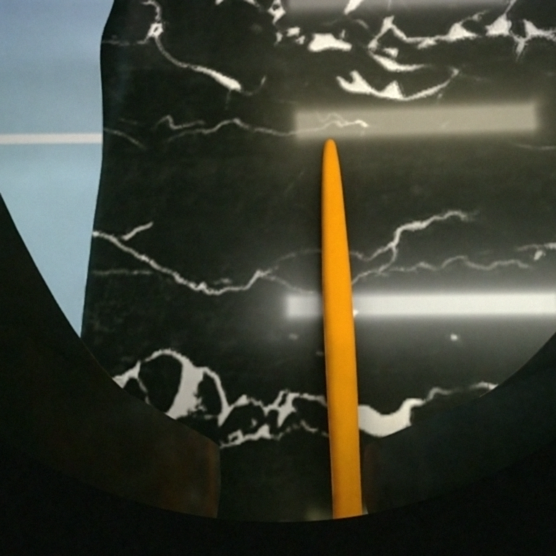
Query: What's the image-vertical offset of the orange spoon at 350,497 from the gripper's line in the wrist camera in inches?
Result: down: 0.7 in
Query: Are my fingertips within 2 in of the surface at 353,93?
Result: no
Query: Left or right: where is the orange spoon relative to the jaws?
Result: right
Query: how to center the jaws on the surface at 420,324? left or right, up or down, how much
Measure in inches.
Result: right: 1.5 in, up: 0.6 in
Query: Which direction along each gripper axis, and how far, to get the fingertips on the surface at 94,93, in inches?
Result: left: 2.5 in, up: 3.2 in, forward: 3.1 in
